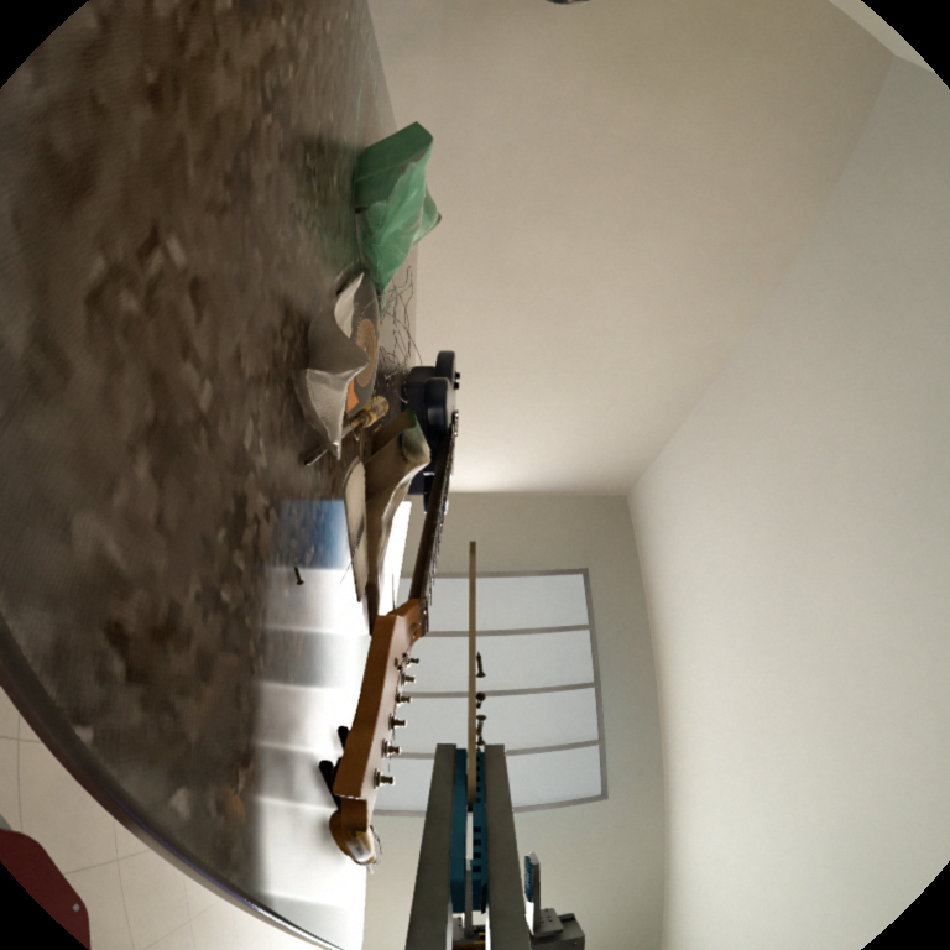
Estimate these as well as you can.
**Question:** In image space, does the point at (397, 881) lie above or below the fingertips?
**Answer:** below

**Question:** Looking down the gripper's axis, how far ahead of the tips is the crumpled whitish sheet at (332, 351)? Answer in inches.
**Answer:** 4.9 inches

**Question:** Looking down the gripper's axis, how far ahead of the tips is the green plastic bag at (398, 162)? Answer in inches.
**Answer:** 8.0 inches

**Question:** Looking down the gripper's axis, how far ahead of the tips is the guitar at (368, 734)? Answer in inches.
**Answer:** 3.1 inches

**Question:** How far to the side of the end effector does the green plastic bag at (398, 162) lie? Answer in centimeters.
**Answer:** left by 5.9 centimeters

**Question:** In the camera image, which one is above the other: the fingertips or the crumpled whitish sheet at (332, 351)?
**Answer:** the crumpled whitish sheet at (332, 351)

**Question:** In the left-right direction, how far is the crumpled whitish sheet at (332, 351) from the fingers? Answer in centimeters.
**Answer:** left by 7.5 centimeters

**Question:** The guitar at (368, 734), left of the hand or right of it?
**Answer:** left

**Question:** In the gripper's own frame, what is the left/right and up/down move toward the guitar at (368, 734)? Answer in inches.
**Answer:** left by 2.2 inches, down by 2.4 inches

